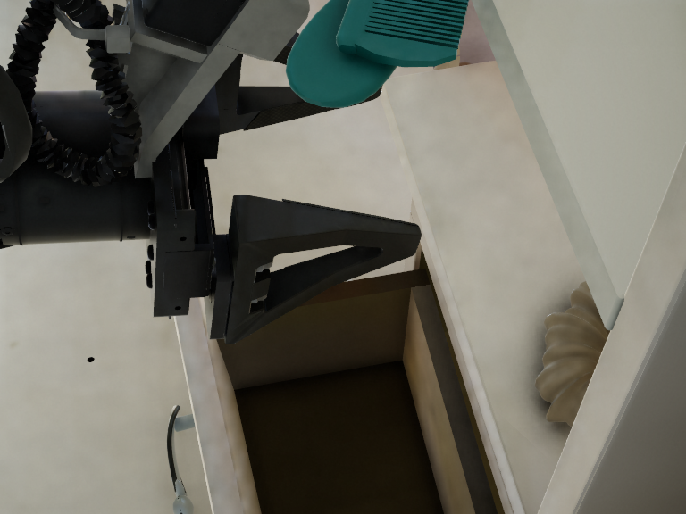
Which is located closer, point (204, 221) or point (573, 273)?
point (204, 221)

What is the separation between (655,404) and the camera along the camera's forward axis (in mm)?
298

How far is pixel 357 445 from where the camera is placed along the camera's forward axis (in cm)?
66.3

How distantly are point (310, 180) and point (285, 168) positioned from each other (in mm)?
19

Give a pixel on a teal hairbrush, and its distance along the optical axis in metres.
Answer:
(318,73), 0.321 metres

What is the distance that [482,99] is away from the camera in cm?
53.4

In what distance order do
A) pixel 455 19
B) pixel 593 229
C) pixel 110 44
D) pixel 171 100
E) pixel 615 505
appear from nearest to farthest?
1. pixel 593 229
2. pixel 455 19
3. pixel 615 505
4. pixel 110 44
5. pixel 171 100

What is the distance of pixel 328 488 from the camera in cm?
64.9

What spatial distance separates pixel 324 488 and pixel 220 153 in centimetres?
24.1

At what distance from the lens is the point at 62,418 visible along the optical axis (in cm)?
68.0

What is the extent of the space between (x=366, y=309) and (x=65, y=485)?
0.615 feet

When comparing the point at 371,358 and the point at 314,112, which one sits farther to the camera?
the point at 371,358

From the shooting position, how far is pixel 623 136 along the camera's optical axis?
309 millimetres

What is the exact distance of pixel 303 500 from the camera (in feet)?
2.116

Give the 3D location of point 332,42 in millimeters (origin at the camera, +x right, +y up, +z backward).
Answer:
(-3, 57, -326)

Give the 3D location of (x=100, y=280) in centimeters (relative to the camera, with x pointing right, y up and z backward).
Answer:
(-14.4, -1.4, -73.0)

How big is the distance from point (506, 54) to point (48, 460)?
424mm

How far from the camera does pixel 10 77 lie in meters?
0.402
